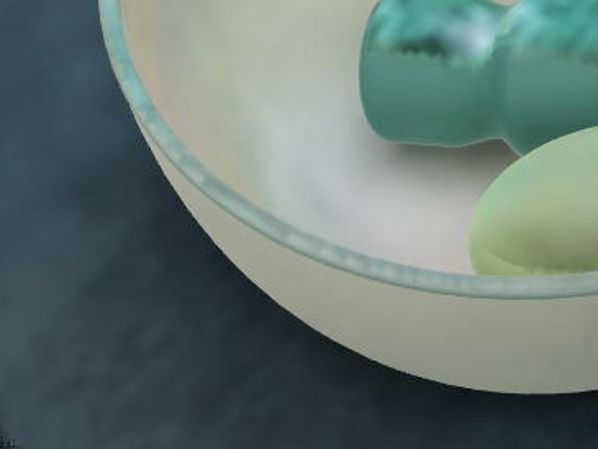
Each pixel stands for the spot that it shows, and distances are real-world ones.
The Euclidean distance from the point at (515, 348) to the point at (158, 418) measures 2.6 inches.
In camera coordinates, the point at (520, 418) has a depth of 18.3 inches.
Seen from the camera, the point at (515, 348) lies at a depth of 16.8 inches.
In this image, the depth of the point at (58, 141) is roughly 19.8 inches.
Measured from the camera, the point at (158, 418) is 18.6 inches away.
The estimated distance from the point at (520, 418) to the point at (58, 141) is 3.3 inches.
From the viewpoint of this photo, the point at (407, 387) is 18.5 inches away.
